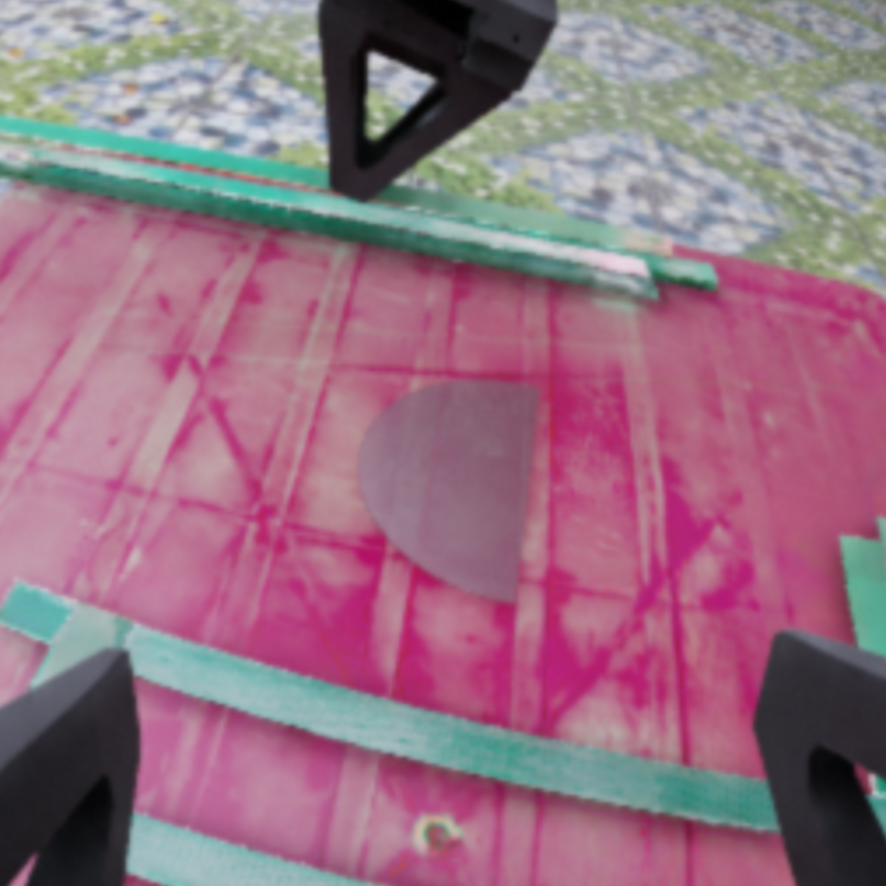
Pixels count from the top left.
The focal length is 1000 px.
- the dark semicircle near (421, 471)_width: 2.1 inches
